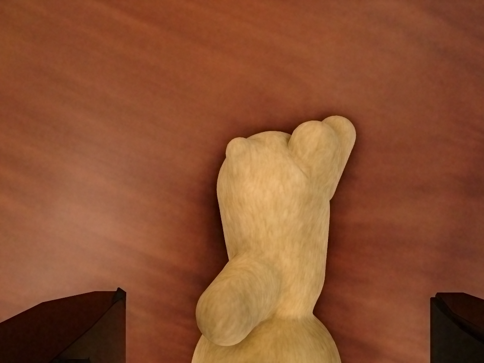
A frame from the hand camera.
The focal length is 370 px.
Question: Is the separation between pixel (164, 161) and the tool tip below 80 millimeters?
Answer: yes

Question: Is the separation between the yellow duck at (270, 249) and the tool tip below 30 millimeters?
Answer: yes

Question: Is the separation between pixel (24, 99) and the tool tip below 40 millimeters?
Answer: no

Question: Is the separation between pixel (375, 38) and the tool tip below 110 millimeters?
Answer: yes

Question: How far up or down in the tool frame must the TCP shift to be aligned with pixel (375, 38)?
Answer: up 60 millimeters

